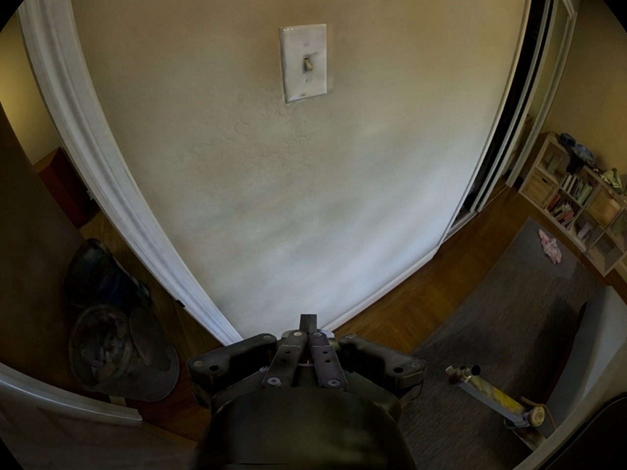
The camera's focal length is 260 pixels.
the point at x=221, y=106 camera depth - 31 cm
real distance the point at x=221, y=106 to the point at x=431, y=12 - 48 cm
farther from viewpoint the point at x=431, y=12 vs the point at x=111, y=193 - the point at x=431, y=12
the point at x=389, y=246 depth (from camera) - 105 cm
